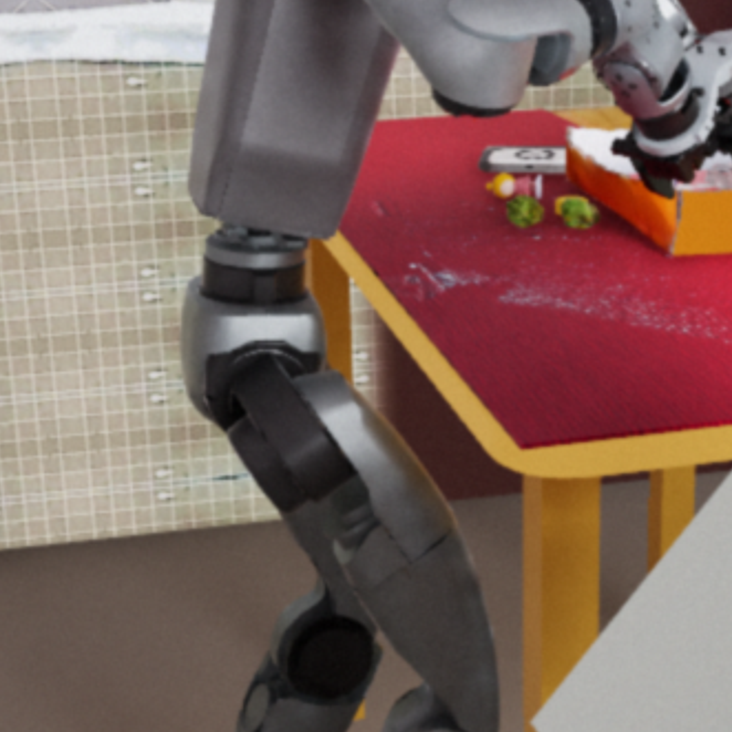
closest between the spot at pixel [684, 480] and the spot at pixel [273, 390] ... the spot at pixel [273, 390]
the spot at pixel [520, 538] / the spot at pixel [273, 390] distance ... 5 feet
distance camera to the spot at pixel [354, 215] ... 6 feet
the spot at pixel [394, 45] z distance from camera ... 5 feet
